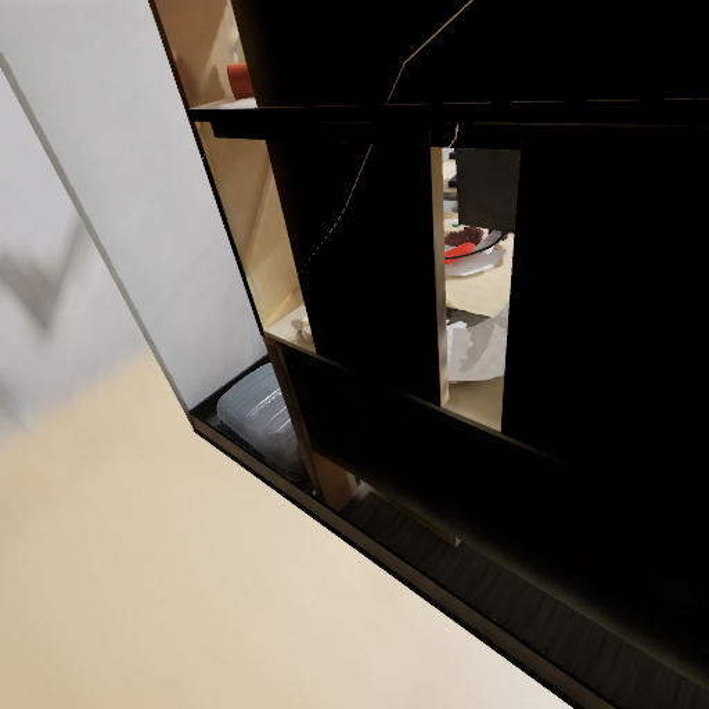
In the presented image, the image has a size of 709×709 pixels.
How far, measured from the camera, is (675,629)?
747 mm

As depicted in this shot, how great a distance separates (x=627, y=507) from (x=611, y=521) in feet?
0.167

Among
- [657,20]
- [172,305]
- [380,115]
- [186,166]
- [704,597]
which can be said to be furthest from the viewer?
[172,305]

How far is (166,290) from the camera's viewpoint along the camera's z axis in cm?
169.8

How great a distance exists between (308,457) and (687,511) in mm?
967

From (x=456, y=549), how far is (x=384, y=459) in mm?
532

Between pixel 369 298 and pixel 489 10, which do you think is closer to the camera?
pixel 489 10

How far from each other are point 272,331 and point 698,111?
0.859 m

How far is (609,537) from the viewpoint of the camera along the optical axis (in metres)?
0.727

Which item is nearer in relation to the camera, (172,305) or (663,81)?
(663,81)

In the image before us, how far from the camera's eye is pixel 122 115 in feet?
4.631

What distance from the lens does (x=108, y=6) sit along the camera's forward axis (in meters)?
1.301

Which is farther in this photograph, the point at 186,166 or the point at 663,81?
the point at 186,166

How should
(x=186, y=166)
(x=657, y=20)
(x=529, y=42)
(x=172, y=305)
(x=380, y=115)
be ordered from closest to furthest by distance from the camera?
(x=657, y=20), (x=529, y=42), (x=380, y=115), (x=186, y=166), (x=172, y=305)

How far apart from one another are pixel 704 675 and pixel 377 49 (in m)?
1.071

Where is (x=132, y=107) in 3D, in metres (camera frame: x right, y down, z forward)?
(-0.695, -0.773, 1.425)

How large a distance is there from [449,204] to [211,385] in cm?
198.9

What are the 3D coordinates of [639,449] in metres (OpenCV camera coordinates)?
(0.359, 0.120, 0.575)

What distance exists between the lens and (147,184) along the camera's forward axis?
60.26 inches

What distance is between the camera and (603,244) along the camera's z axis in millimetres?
466

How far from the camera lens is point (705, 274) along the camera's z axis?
0.422 metres

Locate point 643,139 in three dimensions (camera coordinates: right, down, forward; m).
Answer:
(0.251, -0.187, 0.397)

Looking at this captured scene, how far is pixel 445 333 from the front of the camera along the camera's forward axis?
28.13 inches
